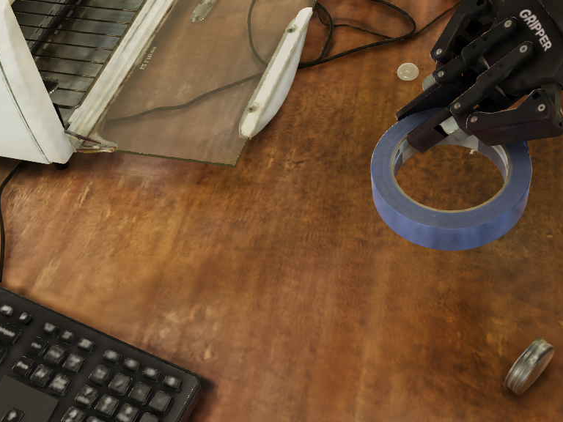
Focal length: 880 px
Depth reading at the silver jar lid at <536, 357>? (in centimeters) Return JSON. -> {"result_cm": 62.3}
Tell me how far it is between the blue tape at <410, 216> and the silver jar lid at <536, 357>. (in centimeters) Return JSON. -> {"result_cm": 14.1}
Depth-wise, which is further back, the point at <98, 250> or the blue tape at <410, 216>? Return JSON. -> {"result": "point at <98, 250>"}
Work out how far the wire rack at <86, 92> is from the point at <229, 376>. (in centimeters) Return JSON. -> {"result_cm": 31.0}
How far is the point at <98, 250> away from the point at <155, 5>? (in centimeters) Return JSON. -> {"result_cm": 31.0}
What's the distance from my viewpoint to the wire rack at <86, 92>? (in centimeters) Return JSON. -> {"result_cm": 82.5}
